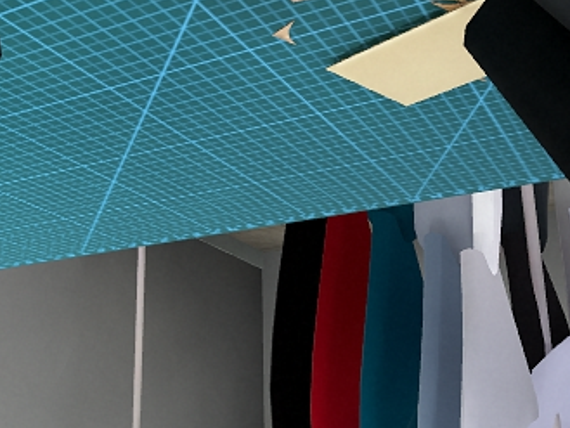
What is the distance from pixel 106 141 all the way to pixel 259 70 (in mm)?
77

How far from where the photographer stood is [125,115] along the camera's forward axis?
28.9 cm

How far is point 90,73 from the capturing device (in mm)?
260

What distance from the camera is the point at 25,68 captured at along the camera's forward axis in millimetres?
255

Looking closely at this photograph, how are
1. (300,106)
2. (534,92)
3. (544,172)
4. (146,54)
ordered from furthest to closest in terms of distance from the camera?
(544,172), (300,106), (146,54), (534,92)

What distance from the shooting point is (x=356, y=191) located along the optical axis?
1.215 feet

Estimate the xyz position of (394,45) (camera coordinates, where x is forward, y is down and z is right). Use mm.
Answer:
(245, -47, 30)

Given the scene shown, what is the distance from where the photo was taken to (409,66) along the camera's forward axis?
257 mm

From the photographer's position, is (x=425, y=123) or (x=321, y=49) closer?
(x=321, y=49)

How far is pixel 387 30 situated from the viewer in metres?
0.24

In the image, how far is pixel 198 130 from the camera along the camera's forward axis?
304 mm

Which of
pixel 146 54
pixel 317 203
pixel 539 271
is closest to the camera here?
pixel 146 54

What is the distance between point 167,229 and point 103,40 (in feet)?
0.61

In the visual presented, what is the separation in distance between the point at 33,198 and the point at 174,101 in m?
0.12

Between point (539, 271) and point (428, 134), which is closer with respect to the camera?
point (428, 134)

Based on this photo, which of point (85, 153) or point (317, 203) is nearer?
point (85, 153)

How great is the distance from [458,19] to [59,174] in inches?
7.00

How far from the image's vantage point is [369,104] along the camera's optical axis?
288mm

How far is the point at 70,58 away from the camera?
0.25 m

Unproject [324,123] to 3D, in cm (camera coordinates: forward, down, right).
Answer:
(30.2, -3.1, 1.4)

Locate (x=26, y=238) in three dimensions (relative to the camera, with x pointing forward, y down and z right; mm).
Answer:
(426, 12, -130)

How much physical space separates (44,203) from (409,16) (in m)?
0.20
